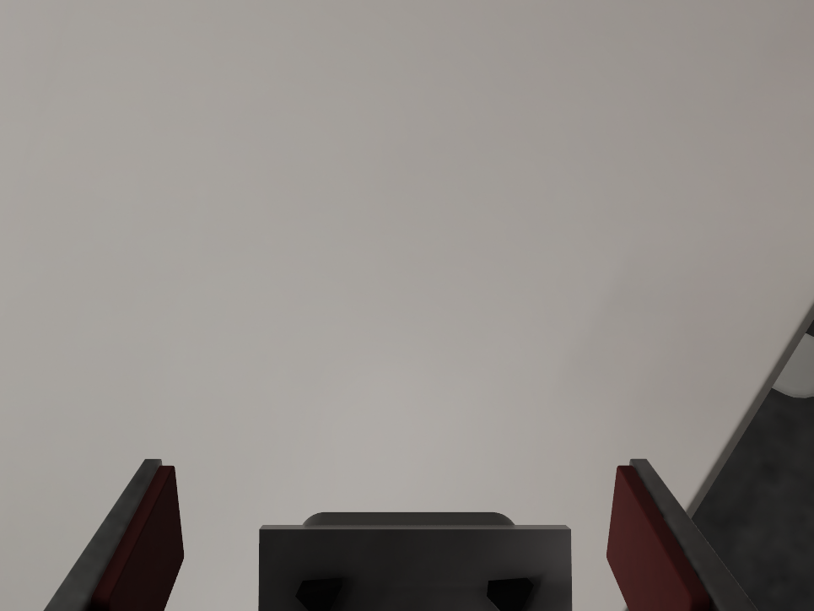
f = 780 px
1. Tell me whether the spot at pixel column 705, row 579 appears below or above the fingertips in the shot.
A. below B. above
A
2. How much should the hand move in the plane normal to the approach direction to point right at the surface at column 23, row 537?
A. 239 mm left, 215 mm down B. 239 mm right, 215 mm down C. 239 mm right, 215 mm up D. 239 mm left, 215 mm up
A
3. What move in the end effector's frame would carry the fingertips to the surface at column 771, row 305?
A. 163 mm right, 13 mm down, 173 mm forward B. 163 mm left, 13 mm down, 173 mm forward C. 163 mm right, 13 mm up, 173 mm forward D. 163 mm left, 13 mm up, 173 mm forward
A
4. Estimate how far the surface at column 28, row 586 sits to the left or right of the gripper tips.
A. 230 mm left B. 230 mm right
A
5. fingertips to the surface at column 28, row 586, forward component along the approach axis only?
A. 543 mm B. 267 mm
B
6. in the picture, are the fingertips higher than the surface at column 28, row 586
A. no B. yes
B
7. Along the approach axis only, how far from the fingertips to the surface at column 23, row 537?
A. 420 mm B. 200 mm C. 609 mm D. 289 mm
D
